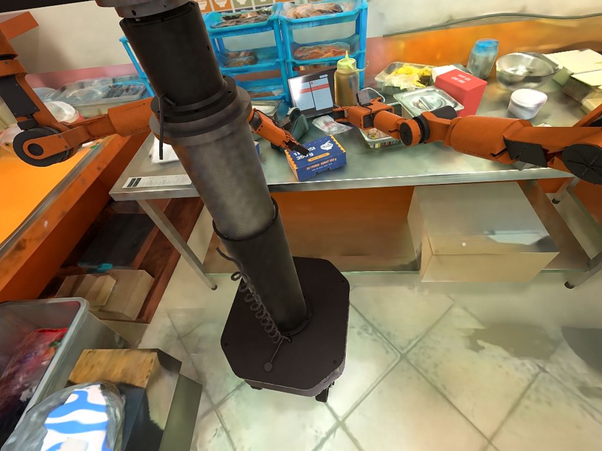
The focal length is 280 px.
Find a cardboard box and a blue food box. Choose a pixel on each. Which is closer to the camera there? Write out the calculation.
Cardboard box: at (108, 292), depth ≈ 149.7 cm
Blue food box: at (305, 165), depth ≈ 87.7 cm
Compare the depths: 87.7 < 149.7
Closer to the camera: blue food box
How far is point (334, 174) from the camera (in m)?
0.91
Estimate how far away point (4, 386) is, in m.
1.17
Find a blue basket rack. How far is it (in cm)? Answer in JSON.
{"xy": [271, 53], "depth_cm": 123.3}
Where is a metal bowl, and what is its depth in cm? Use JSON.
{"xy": [511, 77], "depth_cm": 101.6}
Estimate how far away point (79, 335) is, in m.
1.18
